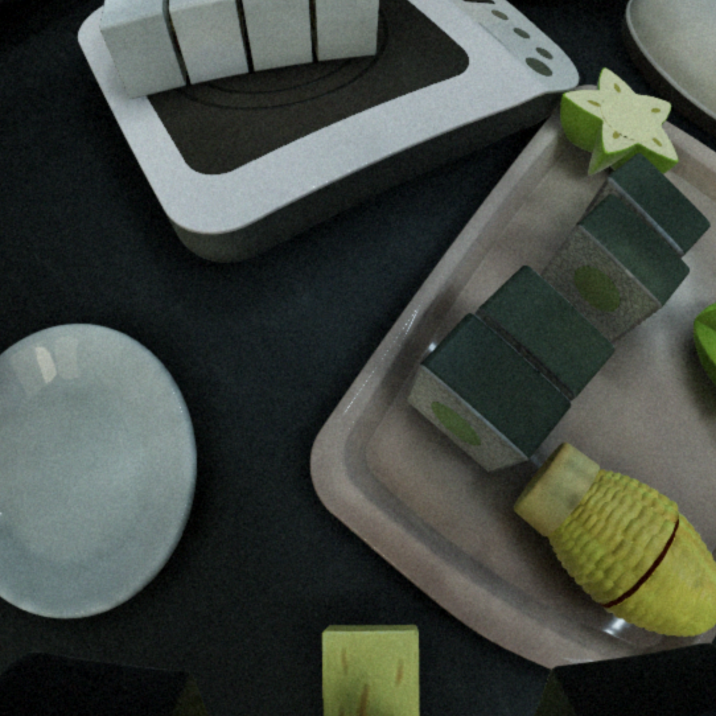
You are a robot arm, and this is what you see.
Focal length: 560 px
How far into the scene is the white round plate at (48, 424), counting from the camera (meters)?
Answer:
0.174 meters
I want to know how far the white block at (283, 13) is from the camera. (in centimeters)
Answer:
16.0 centimeters
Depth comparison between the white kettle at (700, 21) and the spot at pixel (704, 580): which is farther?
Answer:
the white kettle at (700, 21)
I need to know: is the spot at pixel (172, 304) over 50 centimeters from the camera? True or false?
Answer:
false
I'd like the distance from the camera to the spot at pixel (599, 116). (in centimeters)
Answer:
18.5 centimeters
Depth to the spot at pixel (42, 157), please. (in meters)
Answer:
0.216 meters
